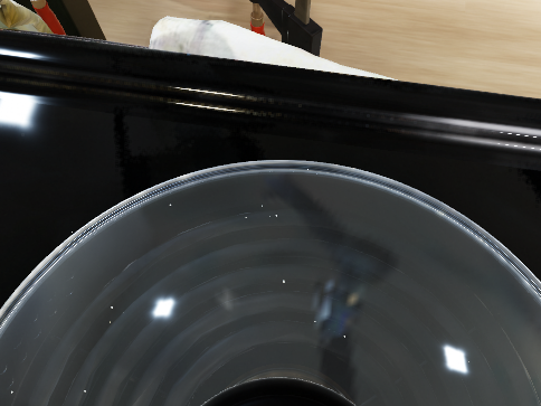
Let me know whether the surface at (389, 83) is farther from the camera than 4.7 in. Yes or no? Yes.
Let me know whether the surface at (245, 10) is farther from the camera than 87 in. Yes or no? No.
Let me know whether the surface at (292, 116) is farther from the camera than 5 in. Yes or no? Yes.
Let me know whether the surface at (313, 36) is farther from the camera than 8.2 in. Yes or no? Yes.
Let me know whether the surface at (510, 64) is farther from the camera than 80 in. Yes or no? No.
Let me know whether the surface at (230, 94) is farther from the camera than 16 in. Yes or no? No.
